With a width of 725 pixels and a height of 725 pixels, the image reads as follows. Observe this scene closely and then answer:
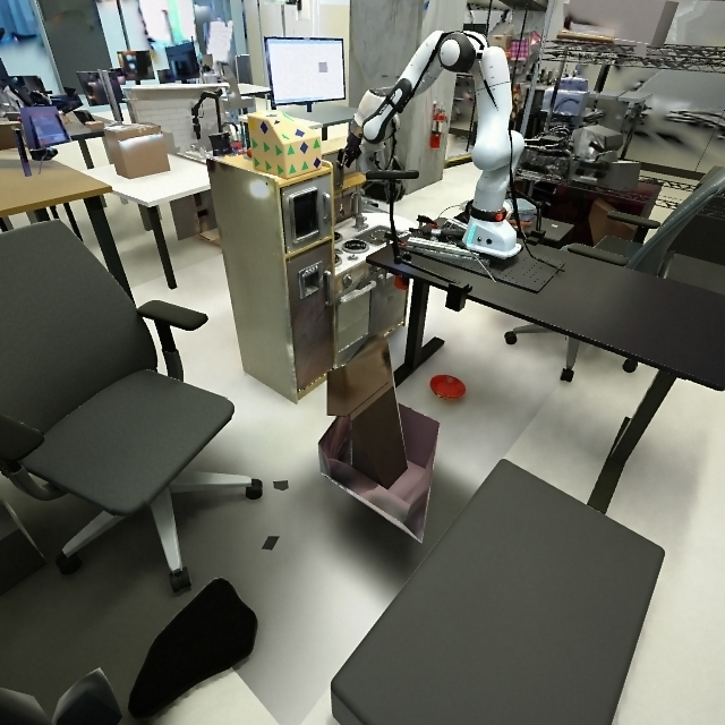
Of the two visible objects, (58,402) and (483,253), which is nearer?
(58,402)

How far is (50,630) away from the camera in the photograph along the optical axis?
132.7 cm

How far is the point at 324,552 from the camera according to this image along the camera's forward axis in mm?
1540

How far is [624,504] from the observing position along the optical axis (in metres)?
1.723

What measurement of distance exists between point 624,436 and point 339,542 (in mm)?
1174

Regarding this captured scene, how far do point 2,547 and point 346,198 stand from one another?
202.0 cm

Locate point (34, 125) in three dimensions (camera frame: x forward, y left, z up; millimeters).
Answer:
(1668, 1225, 887)

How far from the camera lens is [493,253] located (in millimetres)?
1657

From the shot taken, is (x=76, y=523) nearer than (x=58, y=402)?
No

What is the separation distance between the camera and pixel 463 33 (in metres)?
1.397

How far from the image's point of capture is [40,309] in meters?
1.291

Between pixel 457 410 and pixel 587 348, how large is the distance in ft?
3.216

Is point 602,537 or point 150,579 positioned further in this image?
point 150,579

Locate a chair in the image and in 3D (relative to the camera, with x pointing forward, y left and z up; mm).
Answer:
(69, 382), at (1405, 921, -62)

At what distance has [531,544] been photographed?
1329 millimetres

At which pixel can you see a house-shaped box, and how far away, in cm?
(291, 154), 149.8 cm

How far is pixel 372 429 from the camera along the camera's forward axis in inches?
56.06

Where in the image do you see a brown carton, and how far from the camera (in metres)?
(367, 383), 1.416 metres

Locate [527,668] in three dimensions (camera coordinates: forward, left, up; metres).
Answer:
(1.075, -0.397, -0.738)

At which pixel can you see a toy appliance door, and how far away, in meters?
[316, 212], 1.685 meters

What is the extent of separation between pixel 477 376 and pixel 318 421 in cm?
86.4
